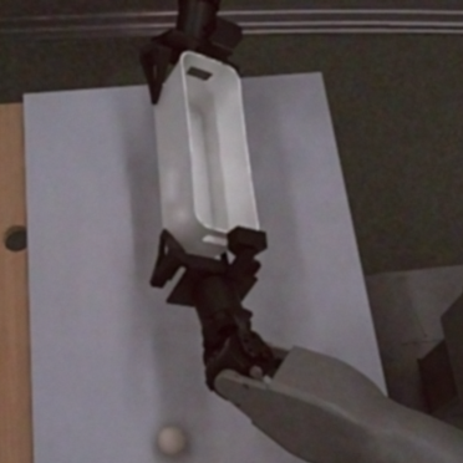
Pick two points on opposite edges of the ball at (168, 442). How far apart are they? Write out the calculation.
Actual span ≈ 3.9 cm
Edge pixels: (160, 451), (181, 430)
Apparent span = √((181 − 160)² + (451 − 430)²) = 30 px
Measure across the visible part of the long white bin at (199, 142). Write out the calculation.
Actual span ≈ 12.4 cm
Edge pixels: (158, 160), (247, 148)
Apparent span = √((247 − 158)² + (160 − 148)²) = 90 px
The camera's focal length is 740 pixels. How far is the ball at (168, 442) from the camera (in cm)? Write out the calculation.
Distance from the camera = focal length × actual span / apparent span = 740 × 3.9 / 30 = 96.2 cm
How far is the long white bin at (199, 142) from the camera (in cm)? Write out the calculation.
Distance from the camera = focal length × actual span / apparent span = 740 × 12.4 / 90 = 102.0 cm
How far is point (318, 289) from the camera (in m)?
1.10
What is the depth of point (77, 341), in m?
1.06
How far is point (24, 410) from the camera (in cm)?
104.4
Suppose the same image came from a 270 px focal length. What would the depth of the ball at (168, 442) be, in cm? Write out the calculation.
Distance from the camera = focal length × actual span / apparent span = 270 × 3.9 / 30 = 35.1 cm
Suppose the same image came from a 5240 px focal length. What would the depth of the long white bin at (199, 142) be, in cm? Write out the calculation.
Distance from the camera = focal length × actual span / apparent span = 5240 × 12.4 / 90 = 722.0 cm
